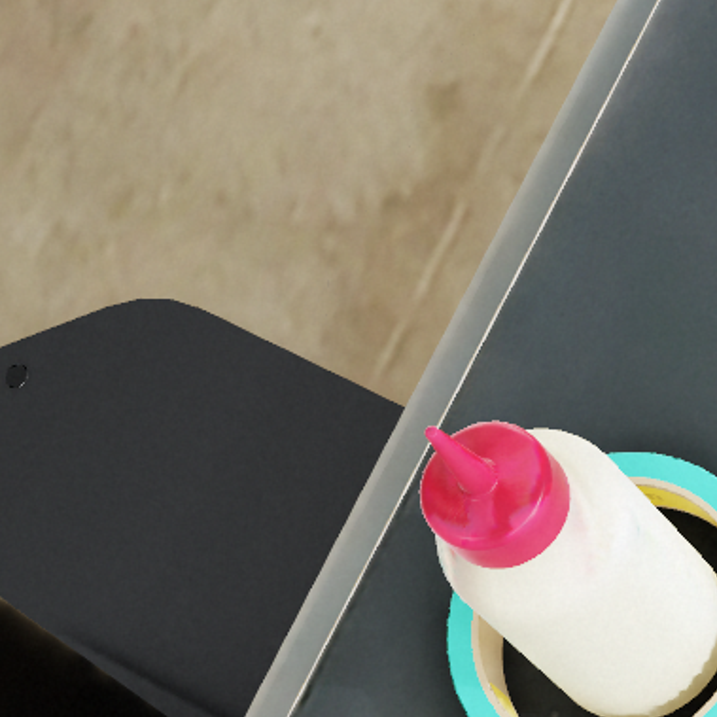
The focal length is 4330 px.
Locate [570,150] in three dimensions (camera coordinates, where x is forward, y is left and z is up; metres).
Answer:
(1.272, -0.062, 0.061)

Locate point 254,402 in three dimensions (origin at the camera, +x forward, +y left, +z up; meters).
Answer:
(2.081, 0.050, -0.021)

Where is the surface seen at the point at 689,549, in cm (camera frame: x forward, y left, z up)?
(114.9, -8.8, -5.1)

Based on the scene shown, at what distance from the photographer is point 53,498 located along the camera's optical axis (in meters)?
2.10

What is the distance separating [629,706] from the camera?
3.792 ft

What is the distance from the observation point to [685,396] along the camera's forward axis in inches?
47.37

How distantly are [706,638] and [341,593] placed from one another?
136 millimetres

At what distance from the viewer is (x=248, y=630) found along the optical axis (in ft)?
6.68

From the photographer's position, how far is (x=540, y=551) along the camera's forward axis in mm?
1077

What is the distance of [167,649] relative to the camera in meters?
2.05

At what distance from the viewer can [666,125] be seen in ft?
4.06

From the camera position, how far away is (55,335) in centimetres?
213.8

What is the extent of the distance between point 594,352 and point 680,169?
0.06 m

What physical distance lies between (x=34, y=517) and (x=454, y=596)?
936mm

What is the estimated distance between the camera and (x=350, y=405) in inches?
81.10
